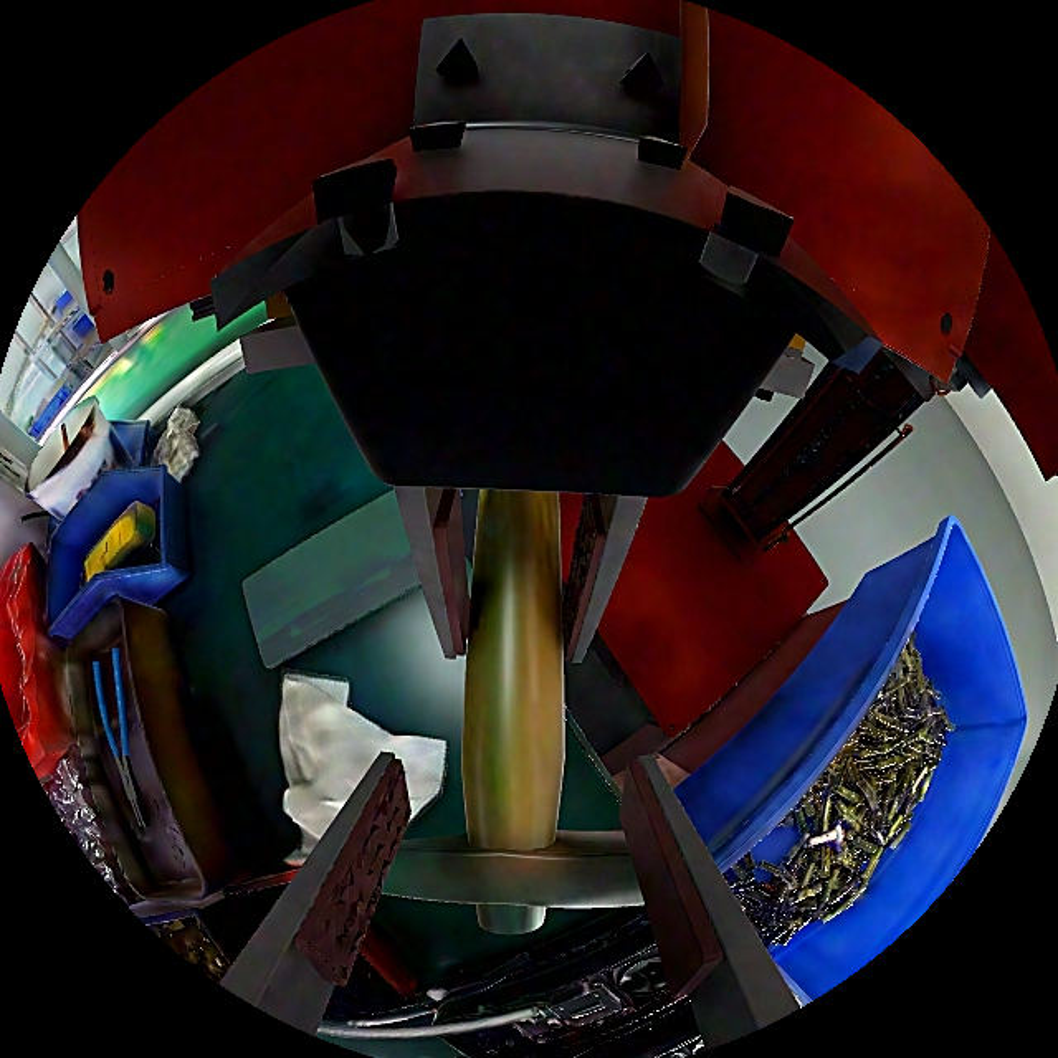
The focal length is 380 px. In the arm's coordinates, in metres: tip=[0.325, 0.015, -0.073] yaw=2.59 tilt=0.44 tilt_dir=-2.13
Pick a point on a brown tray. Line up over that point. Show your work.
Brown tray: at (195, 797)
Where the gripper would land: (517, 780)
Error right in the picture ≈ -0.245 m
Error up in the picture ≈ -0.098 m
Picture right, in the arm's axes = (cos(yaw), sin(yaw)) = (cos(2.59), sin(2.59)) = (-0.852, 0.524)
Picture up, in the arm's axes = (-sin(yaw), cos(yaw)) = (-0.524, -0.852)
Move = error right * picture right + error up * picture up = -0.245 * (-0.852, 0.524) + (-0.098) * (-0.524, -0.852) = (0.260, -0.045) m
Goal = tip + move = (0.325, 0.015) + (0.260, -0.045) = (0.585, -0.030) m
Distance to move = sqrt(0.260^2 + (-0.045)^2) = 0.264 m
Lined up before moving (within 0.02 m)? 0.264 >= 0.02, so no
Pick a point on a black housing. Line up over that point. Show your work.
Black housing: at (627, 946)
Where the gripper would land: (517, 780)
Error right in the picture ≈ 0.061 m
Error up in the picture ≈ -0.149 m
Picture right, in the arm's axes = (cos(yaw), sin(yaw)) = (cos(2.59), sin(2.59)) = (-0.852, 0.524)
Picture up, in the arm's axes = (-sin(yaw), cos(yaw)) = (-0.524, -0.852)
Move = error right * picture right + error up * picture up = 0.061 * (-0.852, 0.524) + (-0.149) * (-0.524, -0.852) = (0.026, 0.159) m
Goal = tip + move = (0.325, 0.015) + (0.026, 0.159) = (0.351, 0.174) m
Distance to move = sqrt(0.026^2 + 0.159^2) = 0.161 m
Lined up before moving (within 0.02 m)? 0.161 >= 0.02, so no
